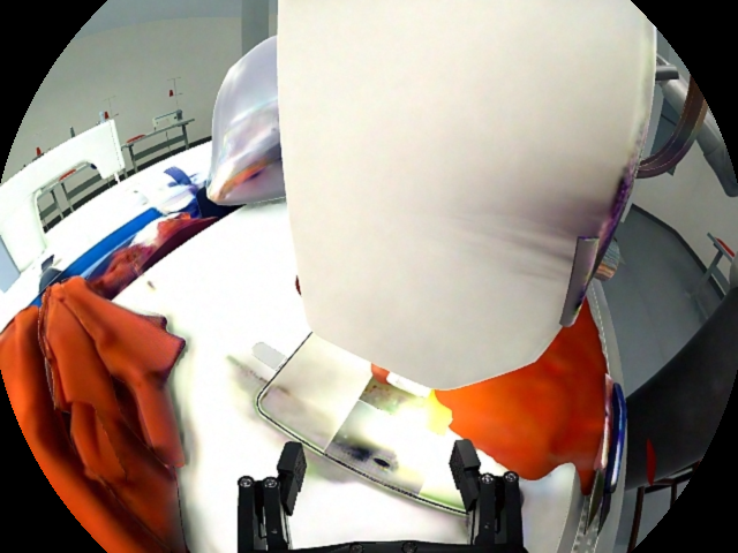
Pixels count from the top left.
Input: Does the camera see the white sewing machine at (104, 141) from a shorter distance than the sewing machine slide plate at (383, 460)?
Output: no
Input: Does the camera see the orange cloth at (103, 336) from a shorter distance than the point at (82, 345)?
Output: no
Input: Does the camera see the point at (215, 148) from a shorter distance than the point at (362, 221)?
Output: no
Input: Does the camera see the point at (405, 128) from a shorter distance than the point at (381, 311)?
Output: yes
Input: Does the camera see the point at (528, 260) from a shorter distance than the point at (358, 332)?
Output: yes
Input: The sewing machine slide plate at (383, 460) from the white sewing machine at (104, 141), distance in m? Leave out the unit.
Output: 0.864
